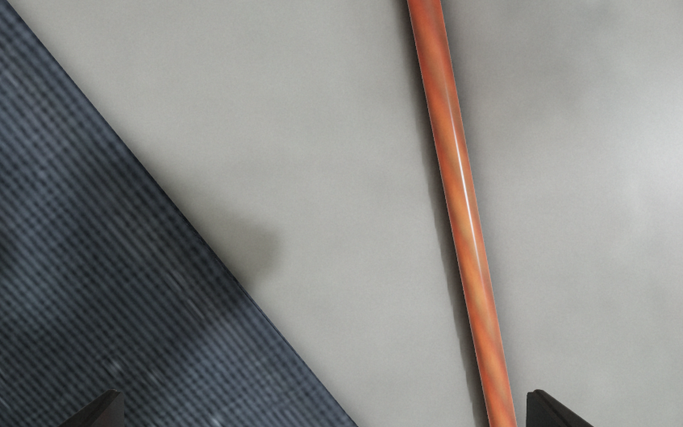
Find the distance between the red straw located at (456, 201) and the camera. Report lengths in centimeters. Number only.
15.2
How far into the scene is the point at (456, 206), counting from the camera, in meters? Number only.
0.152
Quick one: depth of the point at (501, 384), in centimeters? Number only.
16.7
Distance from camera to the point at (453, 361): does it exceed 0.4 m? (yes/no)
no
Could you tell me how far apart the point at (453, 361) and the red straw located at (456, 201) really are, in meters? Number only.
0.055
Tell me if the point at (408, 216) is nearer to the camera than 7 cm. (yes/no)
no
